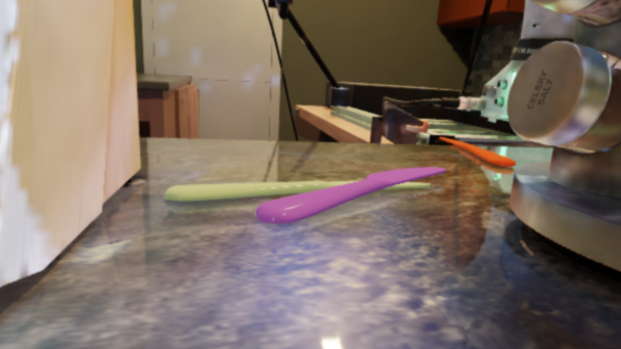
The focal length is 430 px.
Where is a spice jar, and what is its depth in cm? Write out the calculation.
Pixel: (602, 114)
Edges: (567, 149), (592, 48)
Apparent size = sqrt((592 - 567)**2 + (149 - 48)**2) = 104 px
Actual size ~ 4.4 cm
Depth = focal length * actual size / apparent size = 430 * 4.4 / 104 = 18.2 cm
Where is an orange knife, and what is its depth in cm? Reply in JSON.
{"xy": [495, 160], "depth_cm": 39.1}
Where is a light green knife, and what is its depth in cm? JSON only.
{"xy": [302, 185], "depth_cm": 26.5}
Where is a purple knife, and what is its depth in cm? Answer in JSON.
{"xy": [273, 213], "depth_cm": 21.0}
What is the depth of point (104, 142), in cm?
20.5
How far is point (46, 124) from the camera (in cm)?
14.5
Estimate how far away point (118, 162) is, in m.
0.237
